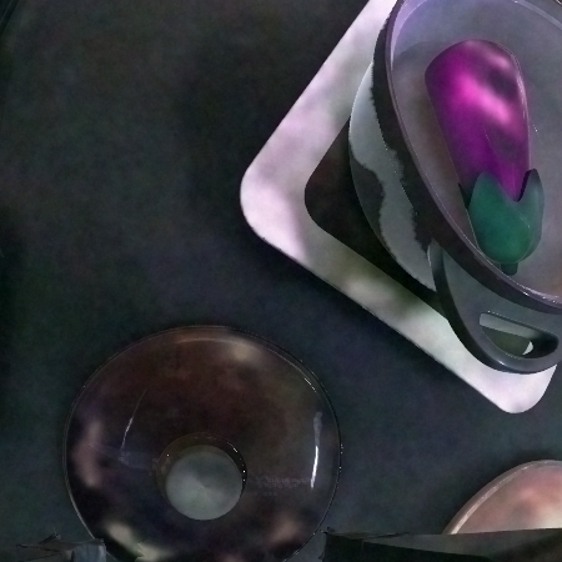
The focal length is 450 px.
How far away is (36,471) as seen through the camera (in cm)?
15.8

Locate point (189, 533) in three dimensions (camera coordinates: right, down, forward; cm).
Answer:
(-3.3, 9.9, 15.2)

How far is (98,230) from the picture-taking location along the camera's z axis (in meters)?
0.175

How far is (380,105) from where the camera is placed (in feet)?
0.358

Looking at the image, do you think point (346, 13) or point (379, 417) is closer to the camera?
point (379, 417)

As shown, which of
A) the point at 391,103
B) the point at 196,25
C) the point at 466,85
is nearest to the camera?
the point at 391,103

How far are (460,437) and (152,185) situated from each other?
0.594ft

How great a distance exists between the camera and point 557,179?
169 millimetres

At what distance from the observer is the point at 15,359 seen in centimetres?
16.2

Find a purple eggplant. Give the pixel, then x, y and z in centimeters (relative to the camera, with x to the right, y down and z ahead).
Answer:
(503, 205), at (7.3, -2.5, 13.3)

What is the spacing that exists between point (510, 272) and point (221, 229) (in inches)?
4.51

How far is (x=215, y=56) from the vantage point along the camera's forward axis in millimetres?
193

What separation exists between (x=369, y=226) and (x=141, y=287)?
0.093 meters

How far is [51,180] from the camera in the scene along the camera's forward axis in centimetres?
17.3

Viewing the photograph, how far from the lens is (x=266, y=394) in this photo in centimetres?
16.4

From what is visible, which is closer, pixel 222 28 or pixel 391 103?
pixel 391 103

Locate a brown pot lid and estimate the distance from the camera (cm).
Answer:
[200,420], 15.8 cm

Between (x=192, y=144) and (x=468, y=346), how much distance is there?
138 millimetres

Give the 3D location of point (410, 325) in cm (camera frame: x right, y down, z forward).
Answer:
(4.7, 1.5, 15.8)
